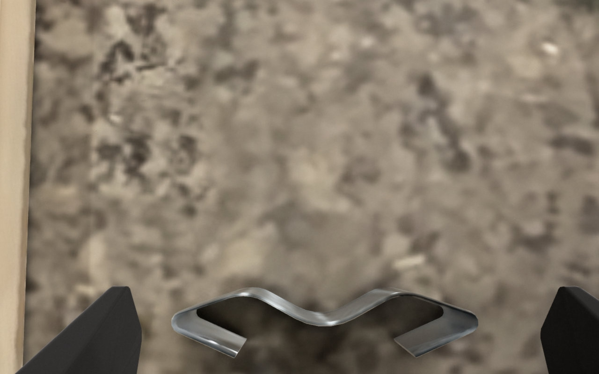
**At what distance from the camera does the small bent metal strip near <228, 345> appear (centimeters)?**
11.0

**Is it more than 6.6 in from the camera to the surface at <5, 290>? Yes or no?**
no

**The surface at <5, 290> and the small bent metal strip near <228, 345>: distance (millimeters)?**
53

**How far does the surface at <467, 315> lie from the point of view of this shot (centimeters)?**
10.9

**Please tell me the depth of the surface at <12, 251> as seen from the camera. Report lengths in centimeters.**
12.3

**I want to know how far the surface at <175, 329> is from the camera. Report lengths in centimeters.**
10.4

